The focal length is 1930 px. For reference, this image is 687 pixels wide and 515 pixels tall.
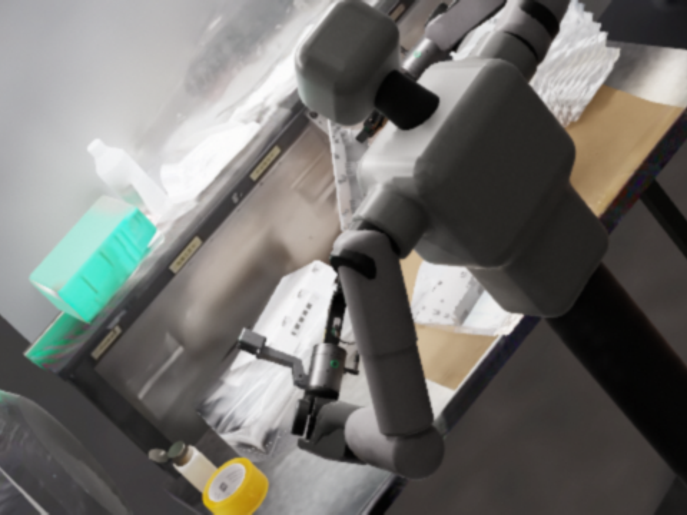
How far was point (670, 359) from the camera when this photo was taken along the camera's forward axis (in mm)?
3077

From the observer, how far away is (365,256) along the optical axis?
274.3 cm

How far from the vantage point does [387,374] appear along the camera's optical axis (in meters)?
2.78

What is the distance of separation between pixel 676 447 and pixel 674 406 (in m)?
0.08

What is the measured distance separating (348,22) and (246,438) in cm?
94.2

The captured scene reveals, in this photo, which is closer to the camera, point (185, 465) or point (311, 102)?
point (311, 102)

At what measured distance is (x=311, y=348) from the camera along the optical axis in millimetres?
3426

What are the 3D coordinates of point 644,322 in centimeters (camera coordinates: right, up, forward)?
(47.7, -10.3, 304.4)

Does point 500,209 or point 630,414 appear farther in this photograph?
point 630,414

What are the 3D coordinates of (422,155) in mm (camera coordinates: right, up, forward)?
(113, 146, 2742)

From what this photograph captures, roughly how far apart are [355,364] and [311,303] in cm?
32.3

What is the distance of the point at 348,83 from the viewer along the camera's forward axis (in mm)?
2718

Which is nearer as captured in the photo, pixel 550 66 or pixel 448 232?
pixel 448 232

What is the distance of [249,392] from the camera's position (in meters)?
3.42

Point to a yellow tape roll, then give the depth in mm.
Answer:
(235, 475), 3412 mm

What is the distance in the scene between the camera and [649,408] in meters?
3.09

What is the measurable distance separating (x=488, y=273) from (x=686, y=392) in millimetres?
421

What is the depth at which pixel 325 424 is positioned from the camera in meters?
3.03
